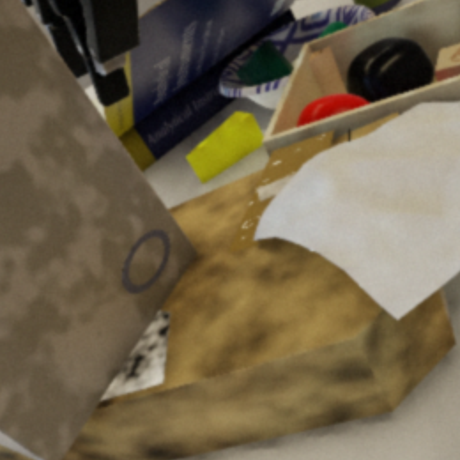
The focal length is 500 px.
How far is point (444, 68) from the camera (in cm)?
30.2
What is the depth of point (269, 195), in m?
0.248
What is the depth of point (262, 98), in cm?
44.2
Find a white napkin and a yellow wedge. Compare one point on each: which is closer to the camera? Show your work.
White napkin: pixel (390, 179), depth ≈ 20.2 cm
Yellow wedge: pixel (223, 147), depth ≈ 41.2 cm
Depths: 20.2 < 41.2
Closer: white napkin
